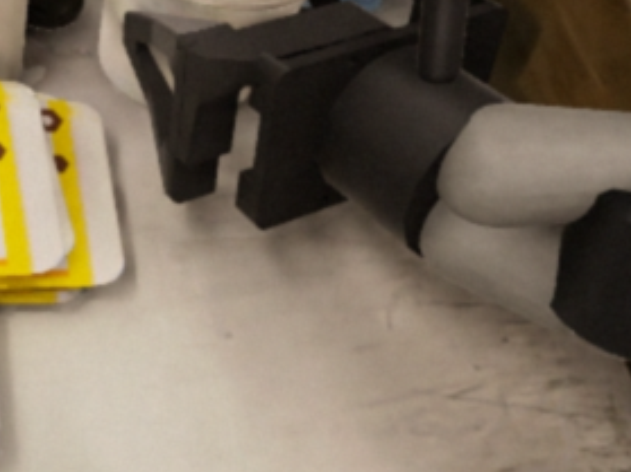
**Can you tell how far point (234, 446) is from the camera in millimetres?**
357 mm

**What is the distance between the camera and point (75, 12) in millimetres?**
466 mm

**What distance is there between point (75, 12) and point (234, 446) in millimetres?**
223 mm

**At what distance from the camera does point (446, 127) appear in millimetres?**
337 mm

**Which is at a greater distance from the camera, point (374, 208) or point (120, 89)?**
Point (120, 89)

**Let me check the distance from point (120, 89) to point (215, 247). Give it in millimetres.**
90 mm

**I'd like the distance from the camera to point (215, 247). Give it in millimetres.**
412 mm

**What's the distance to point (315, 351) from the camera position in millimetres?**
394 mm

